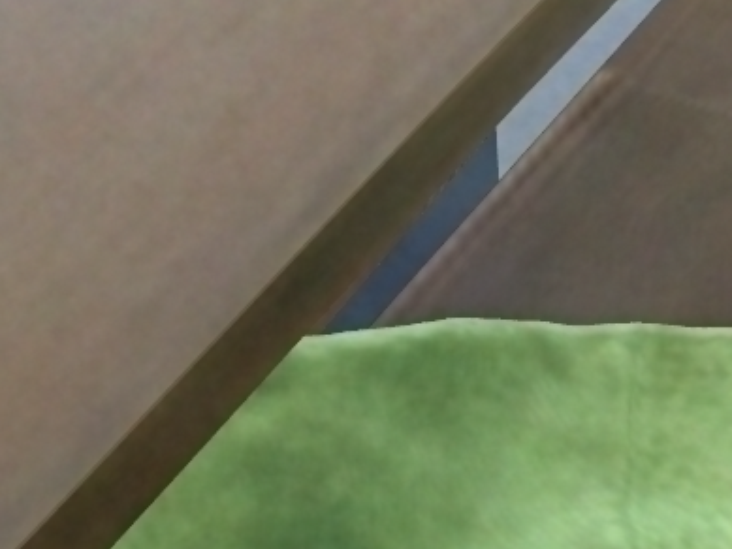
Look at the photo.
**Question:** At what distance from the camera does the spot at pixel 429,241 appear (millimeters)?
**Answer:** Approximately 510 mm

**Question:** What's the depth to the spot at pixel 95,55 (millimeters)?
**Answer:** Approximately 164 mm

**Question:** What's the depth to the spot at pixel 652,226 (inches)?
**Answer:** Approximately 11.5 in

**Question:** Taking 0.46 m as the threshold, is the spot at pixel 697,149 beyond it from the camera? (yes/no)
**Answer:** No

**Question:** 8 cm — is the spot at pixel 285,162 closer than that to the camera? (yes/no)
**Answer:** No

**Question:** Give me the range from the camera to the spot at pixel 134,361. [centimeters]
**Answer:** Approximately 13.1 cm

